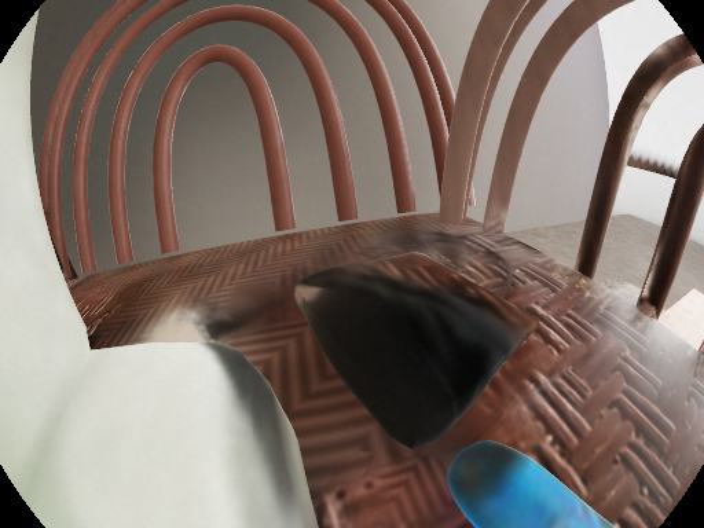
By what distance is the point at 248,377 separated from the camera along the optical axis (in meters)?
0.056

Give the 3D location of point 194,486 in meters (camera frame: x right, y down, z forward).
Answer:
(-0.022, 0.032, 0.026)

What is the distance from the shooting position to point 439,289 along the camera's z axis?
0.124 metres

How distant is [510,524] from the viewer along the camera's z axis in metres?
0.033

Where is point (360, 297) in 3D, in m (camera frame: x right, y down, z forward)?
(0.003, 0.013, 0.107)

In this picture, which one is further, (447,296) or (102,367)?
(447,296)

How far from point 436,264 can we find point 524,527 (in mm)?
133

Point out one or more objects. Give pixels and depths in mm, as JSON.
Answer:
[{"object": "black wedge", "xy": [425, 344], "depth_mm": 85}]

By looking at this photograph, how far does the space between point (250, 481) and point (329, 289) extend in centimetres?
8.9

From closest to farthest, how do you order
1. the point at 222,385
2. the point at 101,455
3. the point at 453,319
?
the point at 101,455 < the point at 222,385 < the point at 453,319

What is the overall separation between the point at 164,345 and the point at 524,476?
8.9 cm

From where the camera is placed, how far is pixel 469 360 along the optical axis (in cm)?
8.0

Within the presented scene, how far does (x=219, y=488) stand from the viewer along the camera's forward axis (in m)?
0.029

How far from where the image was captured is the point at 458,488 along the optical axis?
0.156 ft

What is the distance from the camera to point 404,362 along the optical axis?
7.9cm

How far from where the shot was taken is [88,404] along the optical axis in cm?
3.4

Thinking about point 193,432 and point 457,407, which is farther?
point 457,407

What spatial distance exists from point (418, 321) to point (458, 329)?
15 mm
